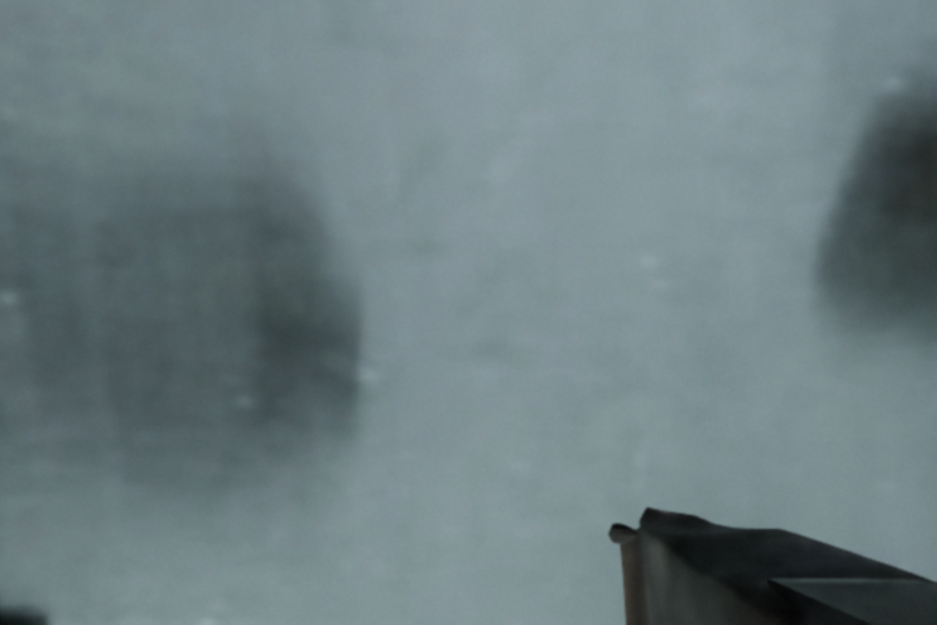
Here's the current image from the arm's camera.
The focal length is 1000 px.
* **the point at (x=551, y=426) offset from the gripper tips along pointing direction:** 6.0 centimeters
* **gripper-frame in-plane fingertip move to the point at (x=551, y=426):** Right 3.5 centimeters, down 1.3 centimeters
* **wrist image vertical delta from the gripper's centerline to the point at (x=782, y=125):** Up 3.7 centimeters
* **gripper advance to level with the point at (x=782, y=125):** 5.4 centimeters
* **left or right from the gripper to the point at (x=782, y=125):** Right
